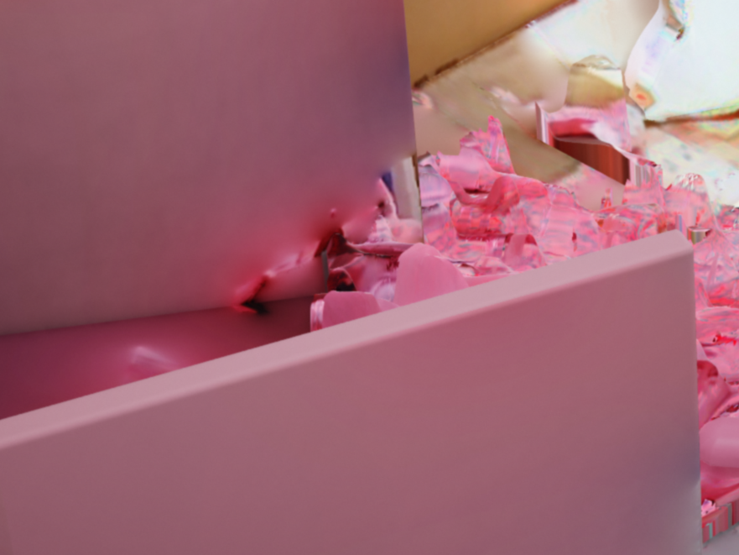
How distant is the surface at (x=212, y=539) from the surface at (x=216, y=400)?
0.15 meters.
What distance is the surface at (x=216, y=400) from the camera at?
2.82 meters.
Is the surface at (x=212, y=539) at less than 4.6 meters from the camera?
Yes.
